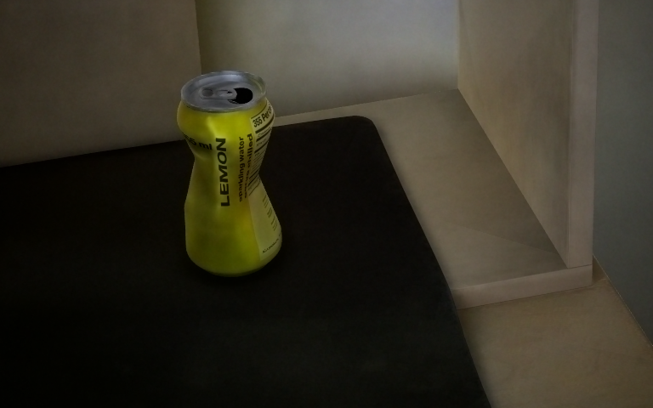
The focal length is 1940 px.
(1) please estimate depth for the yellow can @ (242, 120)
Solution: around 1.18 metres
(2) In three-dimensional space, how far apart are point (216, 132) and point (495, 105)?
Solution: around 0.25 metres
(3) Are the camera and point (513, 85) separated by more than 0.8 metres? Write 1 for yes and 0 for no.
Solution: 1
